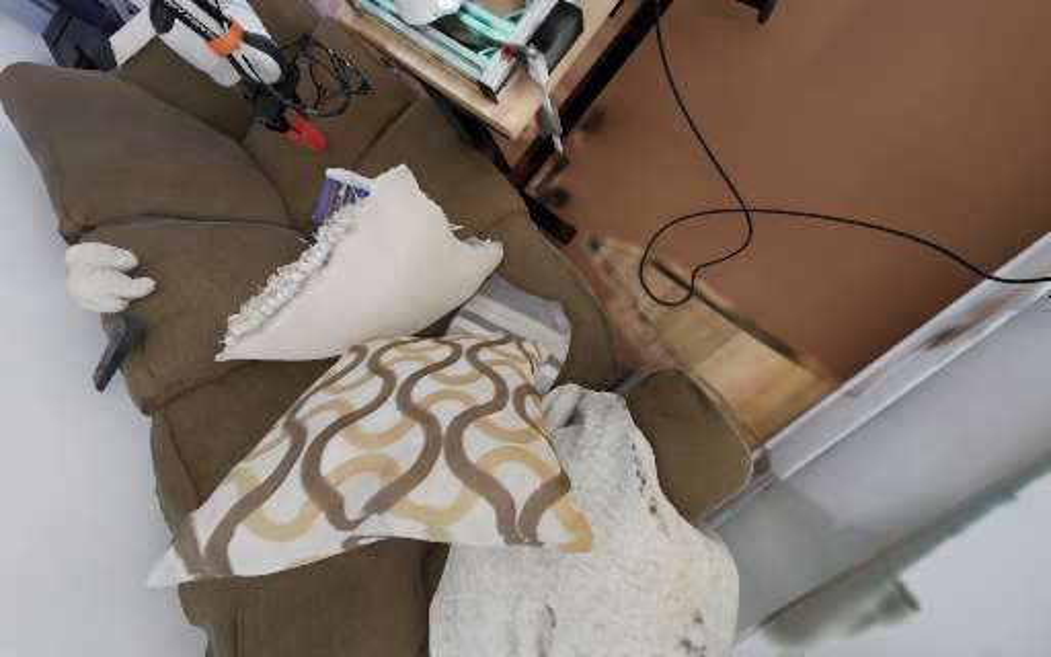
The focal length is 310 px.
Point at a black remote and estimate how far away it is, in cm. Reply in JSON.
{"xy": [124, 335], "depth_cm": 62.8}
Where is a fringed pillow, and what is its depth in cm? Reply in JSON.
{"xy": [376, 286], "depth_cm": 52.5}
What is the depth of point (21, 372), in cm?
64.4
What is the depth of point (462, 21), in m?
0.606
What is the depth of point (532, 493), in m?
0.299
